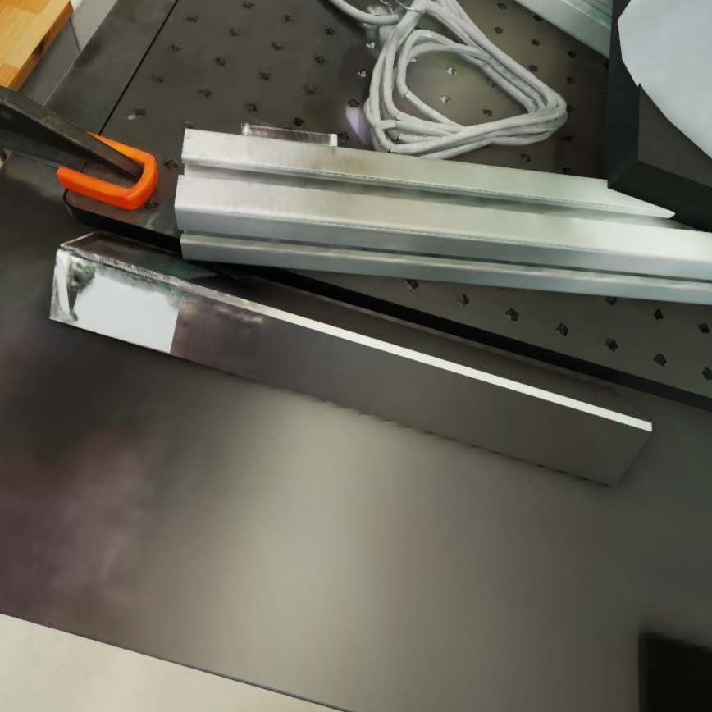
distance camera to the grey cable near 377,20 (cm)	27.1
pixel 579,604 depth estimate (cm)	21.3
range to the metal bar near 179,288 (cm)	18.8
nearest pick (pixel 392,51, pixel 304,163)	pixel 304,163
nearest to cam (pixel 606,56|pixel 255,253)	pixel 255,253
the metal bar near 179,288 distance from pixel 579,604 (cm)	20.9
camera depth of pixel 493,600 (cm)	20.5
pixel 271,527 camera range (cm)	19.1
